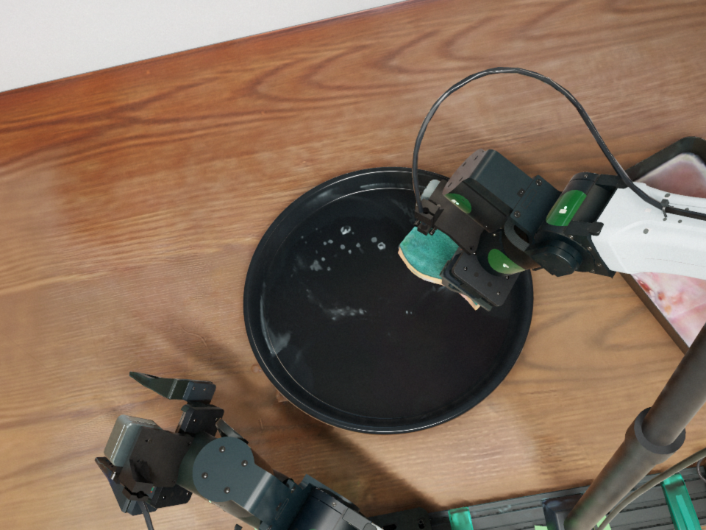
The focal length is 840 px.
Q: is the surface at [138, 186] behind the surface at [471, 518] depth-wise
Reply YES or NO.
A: YES
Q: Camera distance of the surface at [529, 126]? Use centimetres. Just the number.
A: 116.3
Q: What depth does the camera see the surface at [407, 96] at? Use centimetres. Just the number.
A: 120.6
